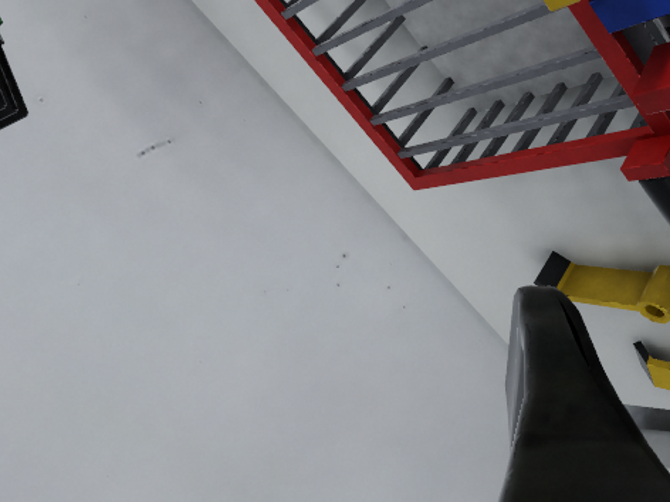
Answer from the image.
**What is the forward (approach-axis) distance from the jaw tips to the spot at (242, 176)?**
Around 34.9 centimeters.

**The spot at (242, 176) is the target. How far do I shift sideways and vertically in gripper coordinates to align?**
Left: 11.2 centimeters and down: 12.3 centimeters.

